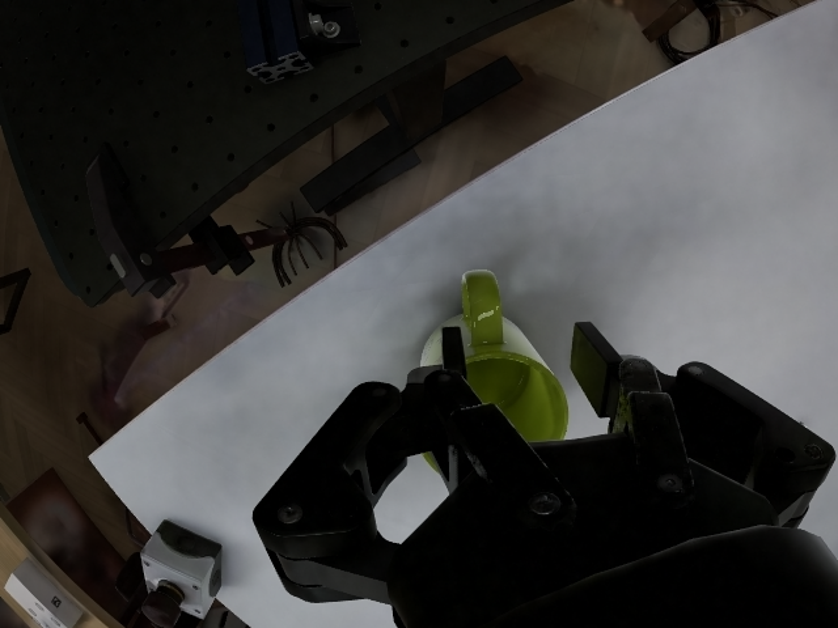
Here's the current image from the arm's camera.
Comparing distances from the fingertips to the emergency stop button box at x=180, y=555 and to pixel x=419, y=247, the shorter one belongs to pixel x=419, y=247.
The approach-axis offset between the TCP and pixel x=507, y=194 is 0.15 metres.
Relative to where the jaws point in the wrist view, pixel x=507, y=194 is 0.05 metres up.
In the pointing direction, the distance still to close between the jaws and pixel x=822, y=288 is 0.14 metres.
Relative to my fingers, pixel x=822, y=288 is on my right.
